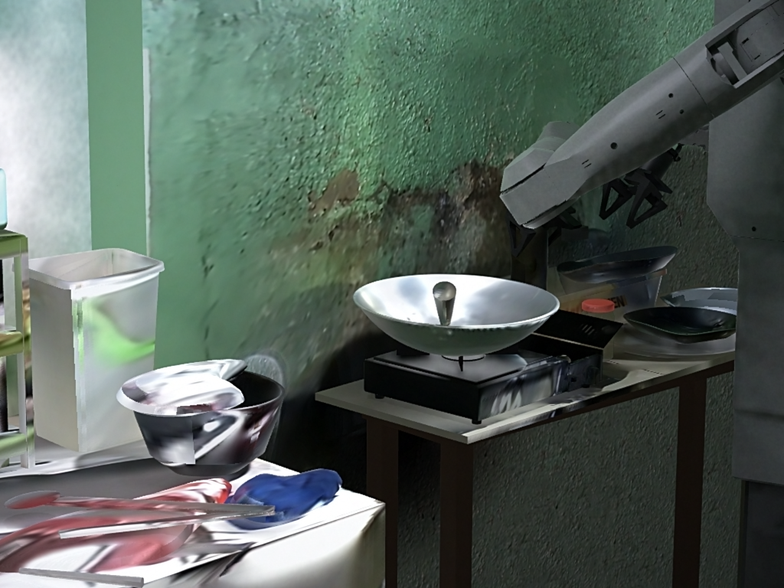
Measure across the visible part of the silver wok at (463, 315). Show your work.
Real span: about 29.3 cm
Edge pixels: (366, 315), (550, 315)
Apparent span = 550 - 366 = 184 px
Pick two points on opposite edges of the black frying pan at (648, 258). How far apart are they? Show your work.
Real span: about 21.2 cm
Edge pixels: (562, 275), (672, 257)
Apparent span = sqrt((672 - 562)^2 + (275 - 257)^2) = 111 px
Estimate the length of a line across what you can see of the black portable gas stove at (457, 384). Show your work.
Real span: about 38.2 cm
Edge pixels: (374, 395), (602, 367)
Apparent span = sqrt((602 - 374)^2 + (395 - 367)^2) = 230 px
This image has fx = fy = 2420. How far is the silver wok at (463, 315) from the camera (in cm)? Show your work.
Distance from the camera = focal length * real span / apparent span = 2420 * 29.3 / 184 = 385.4 cm
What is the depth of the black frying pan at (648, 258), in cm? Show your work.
Distance from the camera = focal length * real span / apparent span = 2420 * 21.2 / 111 = 462.2 cm
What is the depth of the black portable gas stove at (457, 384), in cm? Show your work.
Distance from the camera = focal length * real span / apparent span = 2420 * 38.2 / 230 = 401.9 cm
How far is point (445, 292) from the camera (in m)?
3.72
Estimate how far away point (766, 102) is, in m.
3.86
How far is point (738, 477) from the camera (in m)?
4.03
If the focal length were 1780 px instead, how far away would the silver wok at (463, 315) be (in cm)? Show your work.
Distance from the camera = focal length * real span / apparent span = 1780 * 29.3 / 184 = 283.4 cm
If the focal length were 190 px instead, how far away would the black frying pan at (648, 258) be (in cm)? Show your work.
Distance from the camera = focal length * real span / apparent span = 190 * 21.2 / 111 = 36.3 cm
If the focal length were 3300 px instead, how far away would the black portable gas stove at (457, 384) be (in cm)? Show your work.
Distance from the camera = focal length * real span / apparent span = 3300 * 38.2 / 230 = 548.1 cm
